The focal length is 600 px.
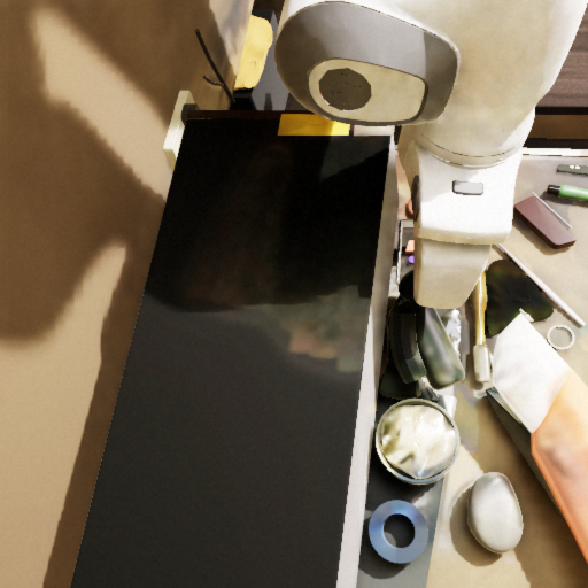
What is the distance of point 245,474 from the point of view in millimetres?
432

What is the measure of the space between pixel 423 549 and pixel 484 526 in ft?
0.176

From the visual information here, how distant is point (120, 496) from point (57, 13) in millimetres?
374

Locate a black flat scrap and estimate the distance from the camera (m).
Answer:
(505, 279), 0.583 m

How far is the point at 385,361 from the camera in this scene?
1.922ft

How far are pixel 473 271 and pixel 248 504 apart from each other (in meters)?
0.232

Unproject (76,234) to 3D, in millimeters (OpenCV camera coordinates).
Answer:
(-187, -51, 515)

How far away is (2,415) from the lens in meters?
0.445

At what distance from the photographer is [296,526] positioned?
413mm

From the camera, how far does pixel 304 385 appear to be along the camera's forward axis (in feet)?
1.463

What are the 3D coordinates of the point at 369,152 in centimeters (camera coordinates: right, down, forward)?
(6.3, -11.9, 50.3)

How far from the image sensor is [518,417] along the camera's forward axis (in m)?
0.497

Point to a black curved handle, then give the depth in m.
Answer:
[402,374], 0.522 m

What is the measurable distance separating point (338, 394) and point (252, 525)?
4.30 inches

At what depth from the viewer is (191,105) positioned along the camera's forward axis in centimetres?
66.7

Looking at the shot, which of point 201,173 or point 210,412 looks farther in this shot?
point 201,173

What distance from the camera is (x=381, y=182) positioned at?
0.491 metres

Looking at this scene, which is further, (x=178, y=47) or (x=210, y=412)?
(x=178, y=47)

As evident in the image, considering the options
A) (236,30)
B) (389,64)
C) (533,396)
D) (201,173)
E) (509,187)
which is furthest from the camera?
(236,30)
